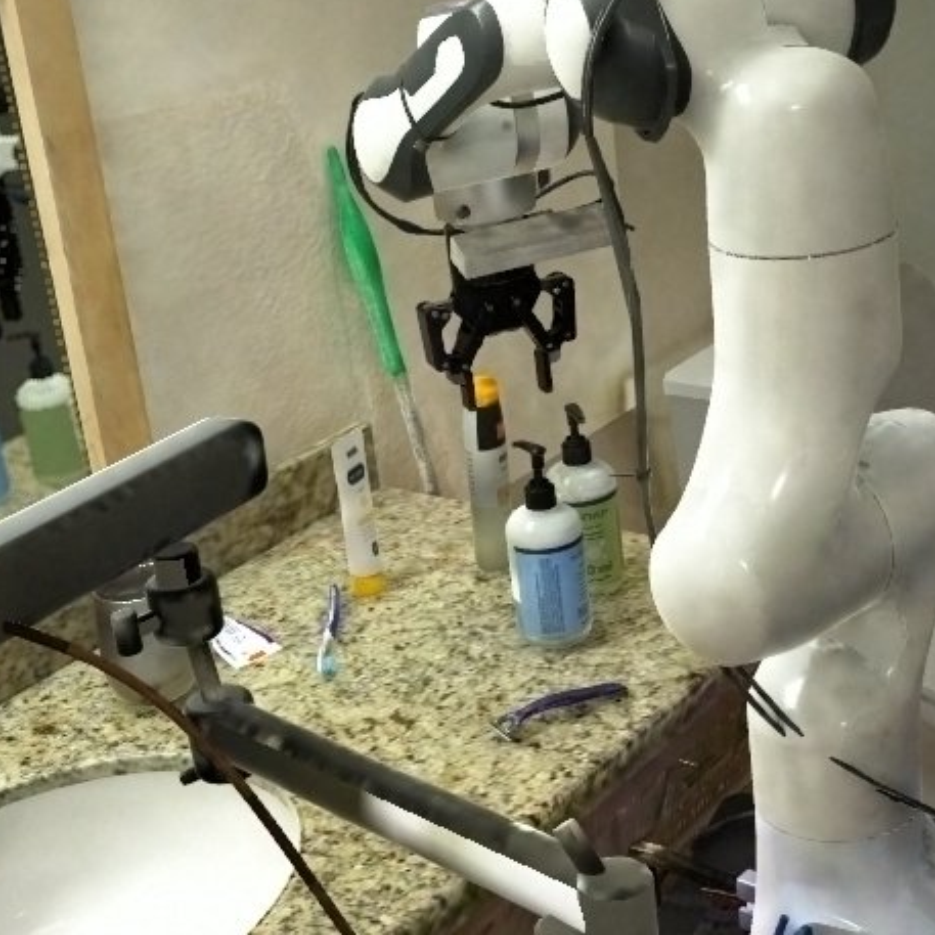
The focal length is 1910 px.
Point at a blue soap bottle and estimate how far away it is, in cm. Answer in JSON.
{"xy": [535, 567], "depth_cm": 166.8}
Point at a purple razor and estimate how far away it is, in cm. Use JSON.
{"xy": [608, 688], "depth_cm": 160.2}
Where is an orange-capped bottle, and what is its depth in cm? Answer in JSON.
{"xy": [492, 475], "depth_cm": 183.4}
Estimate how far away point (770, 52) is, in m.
1.094
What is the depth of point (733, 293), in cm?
111.3
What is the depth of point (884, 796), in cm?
120.9
